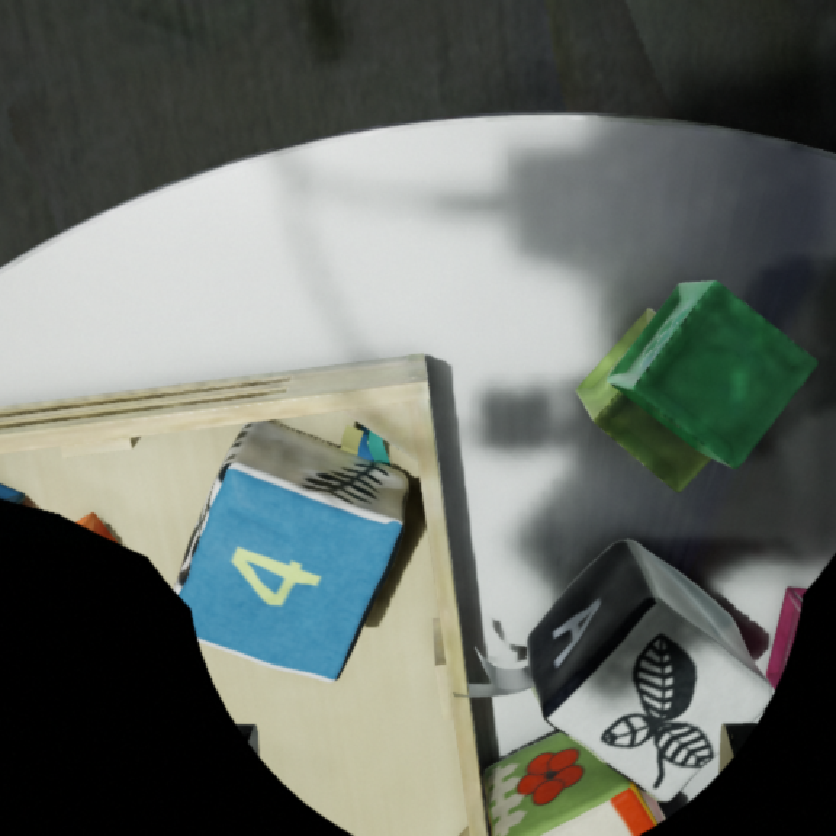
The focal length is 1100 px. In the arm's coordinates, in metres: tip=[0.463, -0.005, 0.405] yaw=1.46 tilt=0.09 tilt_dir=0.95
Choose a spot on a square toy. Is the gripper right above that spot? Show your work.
Square toy: pixel (325, 533)
Spot straight below the gripper: (431, 329)
Error right in the picture: about -0.047 m
Error up in the picture: about -0.068 m
Picture right, in the arm's axes = (cos(yaw), sin(yaw)) = (cos(1.46), sin(1.46)) = (0.111, 0.994)
Picture up, in the arm's axes = (-sin(yaw), cos(yaw)) = (-0.994, 0.111)
Move = error right * picture right + error up * picture up = -0.047 * (0.111, 0.994) + (-0.068) * (-0.994, 0.111) = (0.062, -0.054) m
Target = tip + move = (0.463, -0.005) + (0.062, -0.054) = (0.525, -0.059) m
Distance to move = sqrt(0.062^2 + (-0.054)^2) = 0.082 m
Lined up (within 0.02 m)? 0.082 >= 0.02, so no
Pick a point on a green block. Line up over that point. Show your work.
Green block: pixel (722, 341)
Spot straight below the gripper: (431, 329)
Error right in the picture: about 0.111 m
Error up in the picture: about 0.014 m
Picture right, in the arm's axes = (cos(yaw), sin(yaw)) = (cos(1.46), sin(1.46)) = (0.111, 0.994)
Picture up, in the arm's axes = (-sin(yaw), cos(yaw)) = (-0.994, 0.111)
Move = error right * picture right + error up * picture up = 0.111 * (0.111, 0.994) + 0.014 * (-0.994, 0.111) = (-0.002, 0.112) m
Target = tip + move = (0.463, -0.005) + (-0.002, 0.112) = (0.461, 0.107) m
Distance to move = sqrt((-0.002)^2 + 0.112^2) = 0.112 m
Lined up before moving (within 0.02 m)? 0.112 >= 0.02, so no
